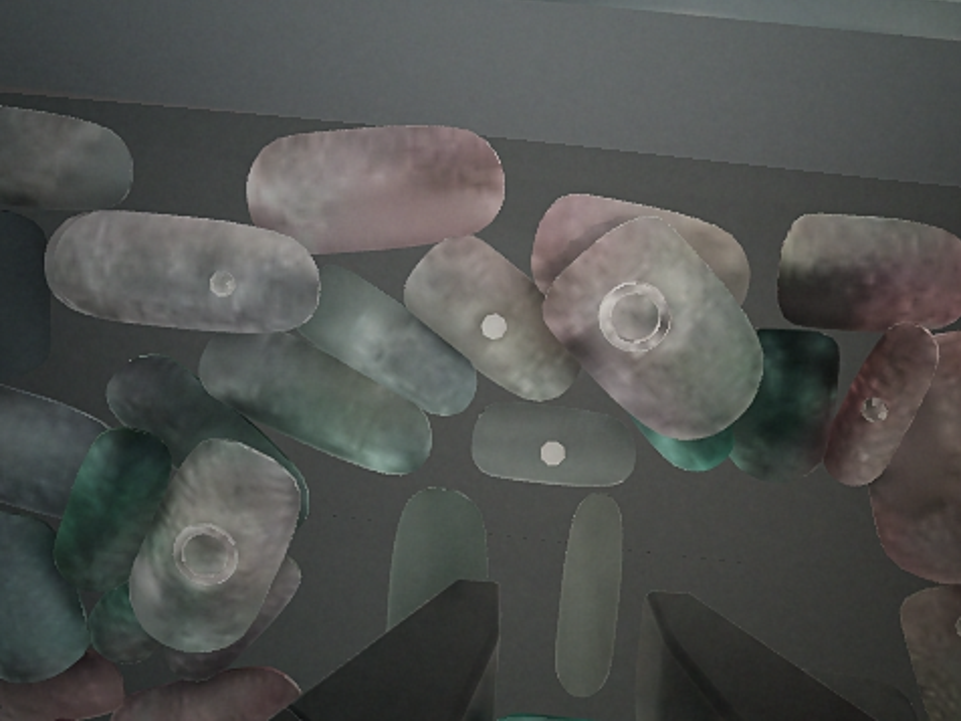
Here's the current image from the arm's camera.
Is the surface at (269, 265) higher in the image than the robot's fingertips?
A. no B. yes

B.

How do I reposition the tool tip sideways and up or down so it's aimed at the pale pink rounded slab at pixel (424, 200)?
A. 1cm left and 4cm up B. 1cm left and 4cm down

A.

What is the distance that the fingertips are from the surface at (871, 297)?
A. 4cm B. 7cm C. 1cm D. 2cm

A.

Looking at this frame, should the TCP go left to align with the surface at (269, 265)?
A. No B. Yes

B.

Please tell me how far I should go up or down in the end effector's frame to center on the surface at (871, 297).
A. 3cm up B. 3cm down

A.

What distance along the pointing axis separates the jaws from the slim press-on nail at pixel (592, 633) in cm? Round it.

1cm

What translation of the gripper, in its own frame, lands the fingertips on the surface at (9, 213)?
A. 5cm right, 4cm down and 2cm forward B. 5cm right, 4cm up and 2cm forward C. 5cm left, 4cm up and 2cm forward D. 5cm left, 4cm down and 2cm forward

C.

